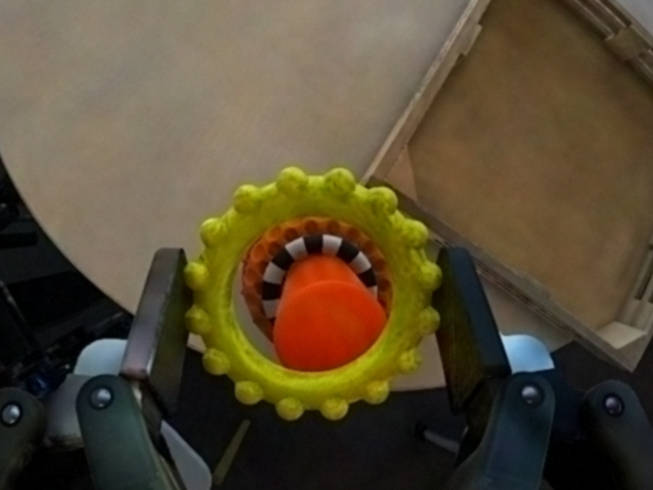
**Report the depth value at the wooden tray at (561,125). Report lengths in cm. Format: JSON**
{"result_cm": 33.1}

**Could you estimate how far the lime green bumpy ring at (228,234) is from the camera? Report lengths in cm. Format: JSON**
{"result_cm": 9.9}

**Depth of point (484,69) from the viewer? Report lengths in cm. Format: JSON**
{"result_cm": 32.3}

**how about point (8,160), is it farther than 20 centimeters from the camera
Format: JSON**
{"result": true}

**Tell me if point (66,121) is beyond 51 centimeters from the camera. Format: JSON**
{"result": false}

